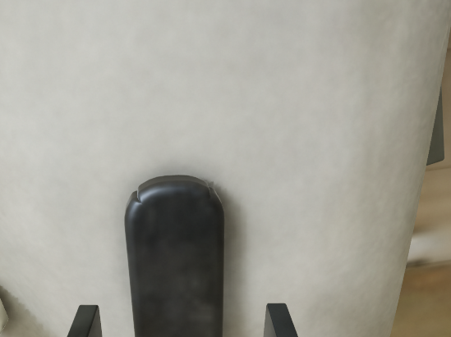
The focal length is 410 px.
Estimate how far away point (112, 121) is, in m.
0.15
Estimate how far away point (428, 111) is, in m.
0.19
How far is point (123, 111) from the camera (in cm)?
15.2
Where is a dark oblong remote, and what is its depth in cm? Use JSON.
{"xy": [176, 208], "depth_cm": 15.2}
